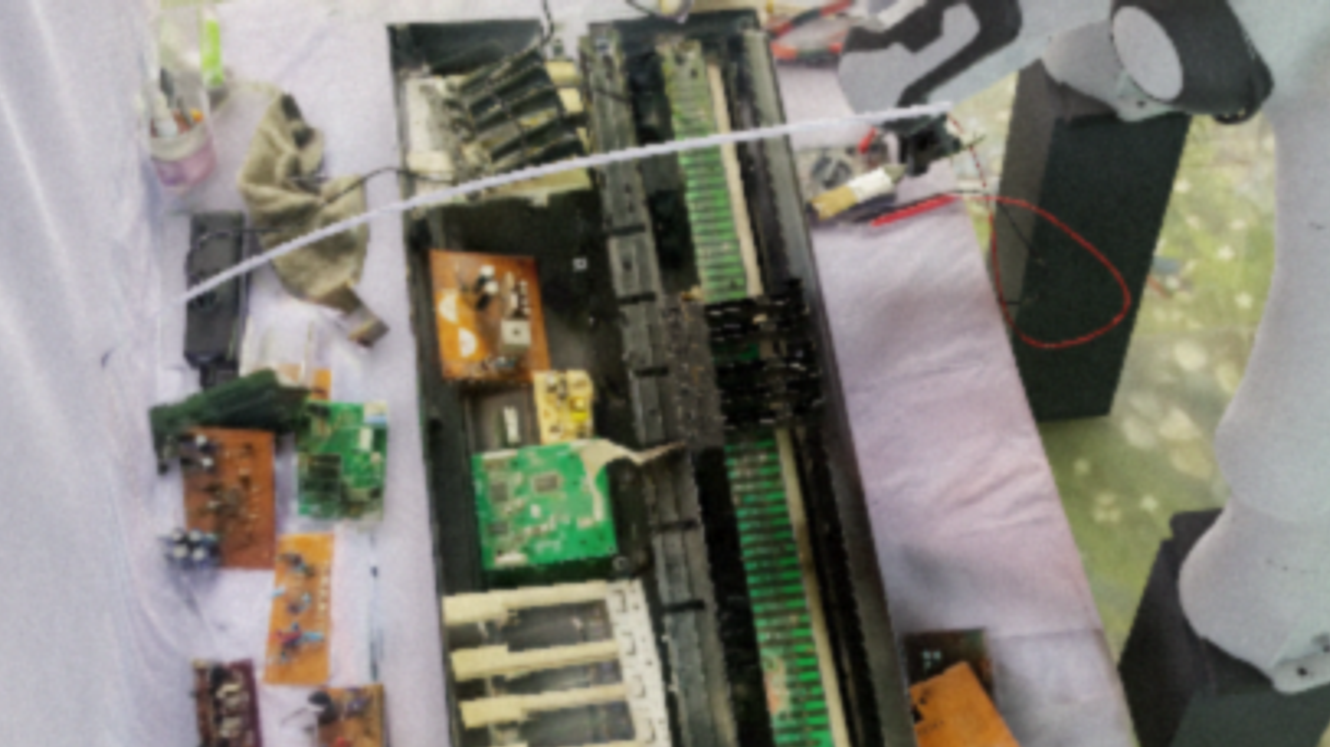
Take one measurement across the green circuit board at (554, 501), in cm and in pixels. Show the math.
True size: about 11.8 cm
Edges: (478, 512), (608, 495)
Apparent size = sqrt((608 - 478)^2 + (512 - 495)^2) = 131 px
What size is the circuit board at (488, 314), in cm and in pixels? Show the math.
True size: about 10.4 cm
Edges: (435, 321), (539, 309)
Apparent size = sqrt((539 - 435)^2 + (321 - 309)^2) = 105 px
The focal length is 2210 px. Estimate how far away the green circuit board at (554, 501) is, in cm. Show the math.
Depth = focal length * true size / apparent size = 2210 * 11.8 / 131 = 199.1 cm
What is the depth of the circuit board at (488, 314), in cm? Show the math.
Depth = focal length * true size / apparent size = 2210 * 10.4 / 105 = 218.9 cm
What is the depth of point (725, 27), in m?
2.24
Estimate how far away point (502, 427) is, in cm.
204.6
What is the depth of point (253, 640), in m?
1.96
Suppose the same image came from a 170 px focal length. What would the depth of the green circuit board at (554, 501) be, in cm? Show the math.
Depth = focal length * true size / apparent size = 170 * 11.8 / 131 = 15.3 cm
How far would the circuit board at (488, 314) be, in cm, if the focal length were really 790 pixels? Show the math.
Depth = focal length * true size / apparent size = 790 * 10.4 / 105 = 78.2 cm
